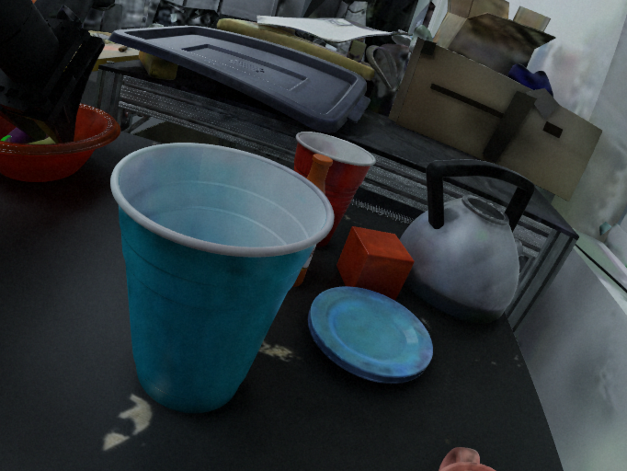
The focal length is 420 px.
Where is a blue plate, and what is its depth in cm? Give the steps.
Location: (381, 342)
Edges: (312, 302), (430, 361)
Size in pixels = sqrt((430 - 312)^2 + (361 - 302)^2) = 132 px
Real size: about 9.7 cm
Depth = focal length * real size / size in pixels = 420 * 9.7 / 132 = 30.9 cm
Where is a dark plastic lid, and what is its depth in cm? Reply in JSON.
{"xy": [303, 82], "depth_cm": 61.5}
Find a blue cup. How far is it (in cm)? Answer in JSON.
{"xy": [189, 346], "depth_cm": 17.4}
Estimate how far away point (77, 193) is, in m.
0.373
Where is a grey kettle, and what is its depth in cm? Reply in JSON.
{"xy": [468, 256], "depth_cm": 35.4}
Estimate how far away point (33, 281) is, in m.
0.255
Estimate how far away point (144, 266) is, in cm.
15.5
